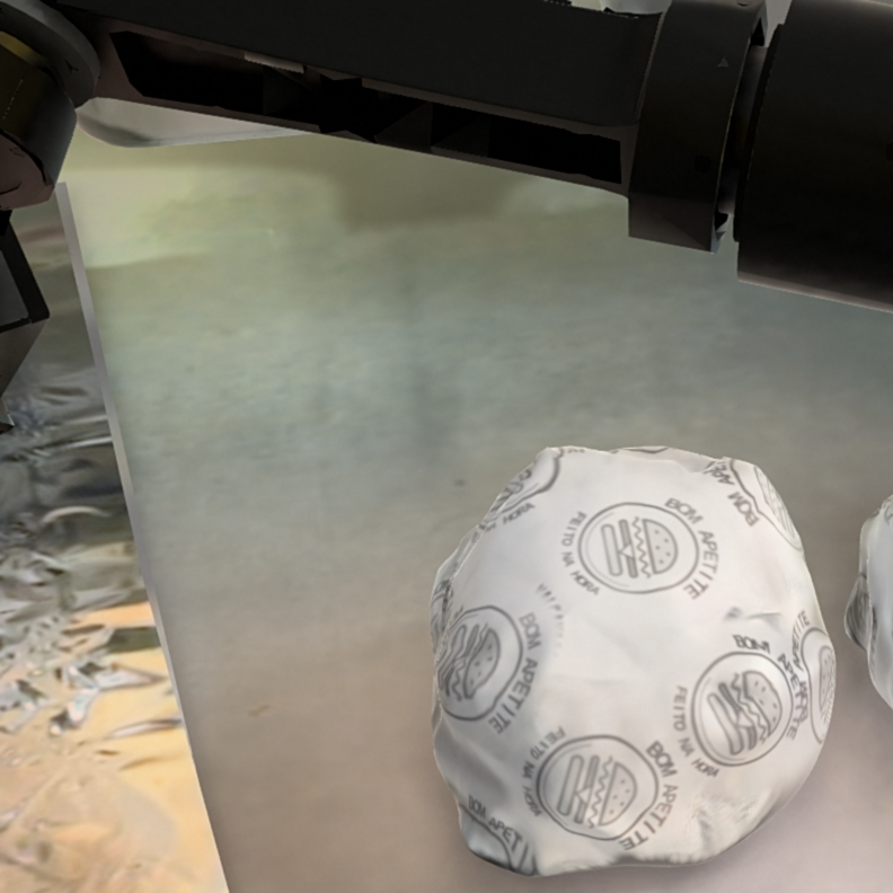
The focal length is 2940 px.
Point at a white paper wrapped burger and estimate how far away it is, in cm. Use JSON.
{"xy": [650, 584], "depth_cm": 84.7}
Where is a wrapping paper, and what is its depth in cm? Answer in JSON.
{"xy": [77, 268], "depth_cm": 110.8}
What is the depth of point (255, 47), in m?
0.650
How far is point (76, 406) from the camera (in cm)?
104.2
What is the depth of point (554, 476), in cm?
87.8
